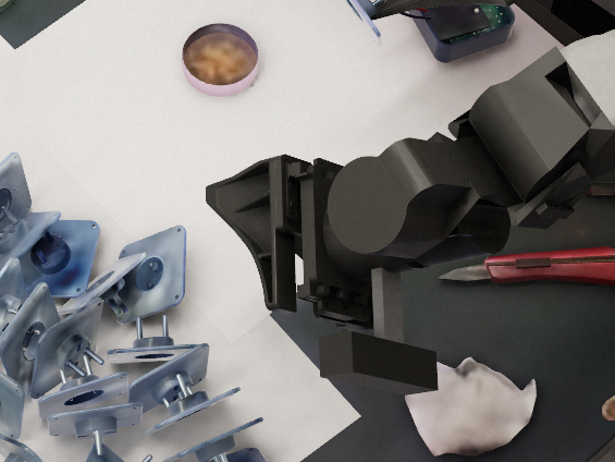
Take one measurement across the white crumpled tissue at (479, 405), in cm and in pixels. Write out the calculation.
Real span ≈ 9.0 cm
Edges: (411, 415), (535, 397)
Span in the image = √((535 - 411)² + (415 - 397)²) = 125 px
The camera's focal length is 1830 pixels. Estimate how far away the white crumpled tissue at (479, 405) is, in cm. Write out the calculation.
Distance = focal length × real span / span in the image = 1830 × 9.0 / 125 = 131.8 cm
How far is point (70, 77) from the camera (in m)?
1.452
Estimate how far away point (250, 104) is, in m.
1.439
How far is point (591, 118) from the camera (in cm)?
110.7
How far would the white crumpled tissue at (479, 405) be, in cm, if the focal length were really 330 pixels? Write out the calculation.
Distance = focal length × real span / span in the image = 330 × 9.0 / 125 = 23.8 cm
